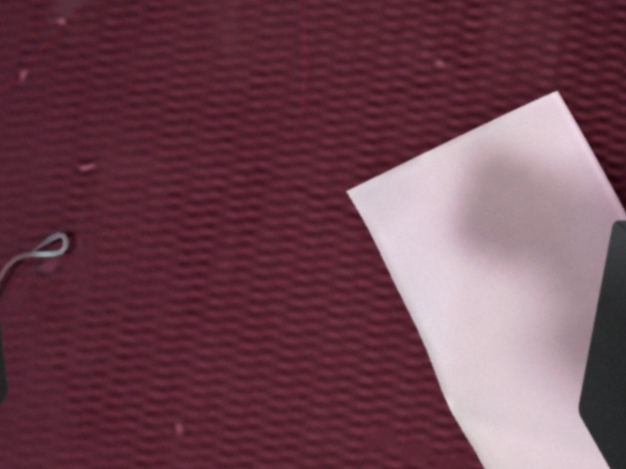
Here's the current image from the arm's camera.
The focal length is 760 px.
* **depth reading for the loose thread seen at <63, 248>:** 18.8 cm
* **range to the spot at pixel <223, 96>:** 19.0 cm
* **the spot at pixel <483, 456> depth:** 18.2 cm
* **the spot at pixel <252, 368> distance to camera:** 18.7 cm
* **the loose thread seen at <63, 248> distance from the spot at pixel <483, 456>:** 11.4 cm
